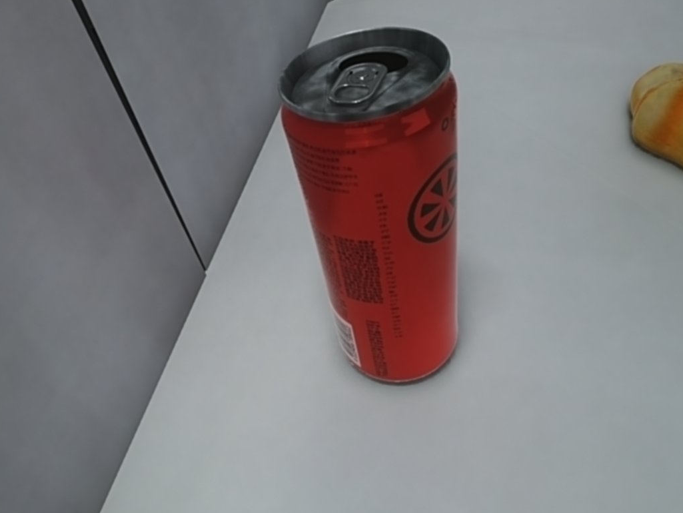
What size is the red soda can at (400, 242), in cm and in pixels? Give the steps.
True size ≈ 14.6 cm
Endpoints: (352, 31), (430, 373)
Size in pixels = √((430 − 352)² + (373 − 31)²) = 351 px
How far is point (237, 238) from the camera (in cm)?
34.9
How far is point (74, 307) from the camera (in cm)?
22.3
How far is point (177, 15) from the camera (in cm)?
29.1
